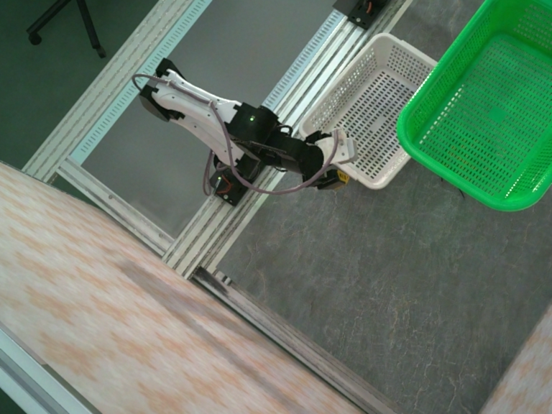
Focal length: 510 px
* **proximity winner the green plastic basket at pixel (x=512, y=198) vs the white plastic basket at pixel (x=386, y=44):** The green plastic basket.
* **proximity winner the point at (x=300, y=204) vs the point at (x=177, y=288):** The point at (x=177, y=288).
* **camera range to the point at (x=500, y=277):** 1.2 metres.
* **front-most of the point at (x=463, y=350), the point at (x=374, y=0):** The point at (x=463, y=350).
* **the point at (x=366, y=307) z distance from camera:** 1.2 metres.
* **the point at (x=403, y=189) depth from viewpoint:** 1.3 metres.
